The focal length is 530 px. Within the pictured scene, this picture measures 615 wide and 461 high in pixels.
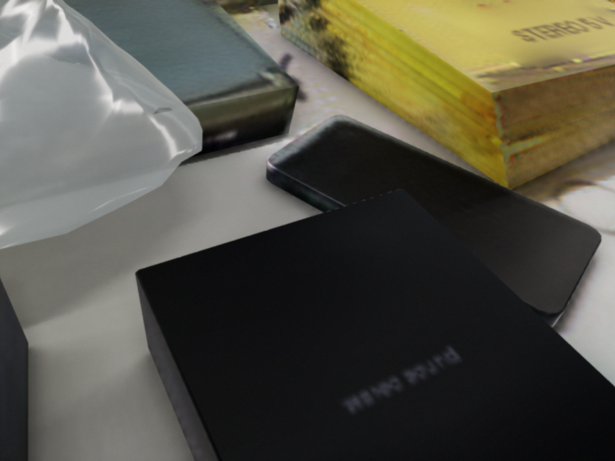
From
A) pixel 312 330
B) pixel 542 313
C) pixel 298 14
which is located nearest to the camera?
pixel 312 330

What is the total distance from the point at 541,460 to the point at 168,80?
282 mm

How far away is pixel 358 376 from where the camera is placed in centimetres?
16.9

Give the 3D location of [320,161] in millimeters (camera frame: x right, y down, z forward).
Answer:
(8, -41, 319)

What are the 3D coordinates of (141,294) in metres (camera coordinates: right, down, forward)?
(-0.061, 0.024, 0.194)

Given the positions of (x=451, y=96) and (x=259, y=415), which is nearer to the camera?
(x=259, y=415)

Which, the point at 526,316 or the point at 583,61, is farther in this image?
the point at 583,61

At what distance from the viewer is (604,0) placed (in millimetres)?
399

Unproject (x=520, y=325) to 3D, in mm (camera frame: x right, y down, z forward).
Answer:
(75, 33, 191)

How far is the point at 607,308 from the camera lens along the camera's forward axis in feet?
0.892

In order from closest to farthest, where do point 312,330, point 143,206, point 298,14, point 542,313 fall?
1. point 312,330
2. point 542,313
3. point 143,206
4. point 298,14

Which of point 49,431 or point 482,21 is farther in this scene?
point 482,21

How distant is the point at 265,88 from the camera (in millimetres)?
334

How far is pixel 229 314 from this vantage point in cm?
18.2

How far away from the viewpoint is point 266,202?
0.307m

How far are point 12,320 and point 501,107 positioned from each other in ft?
0.825

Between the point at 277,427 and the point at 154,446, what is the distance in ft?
0.226

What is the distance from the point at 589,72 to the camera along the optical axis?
307 millimetres

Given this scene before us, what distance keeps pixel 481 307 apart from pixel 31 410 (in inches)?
6.85

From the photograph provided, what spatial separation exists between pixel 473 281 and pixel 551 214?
4.90 inches

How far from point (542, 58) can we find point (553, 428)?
0.226m

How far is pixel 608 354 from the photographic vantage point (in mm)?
251

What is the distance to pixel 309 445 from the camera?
151 mm
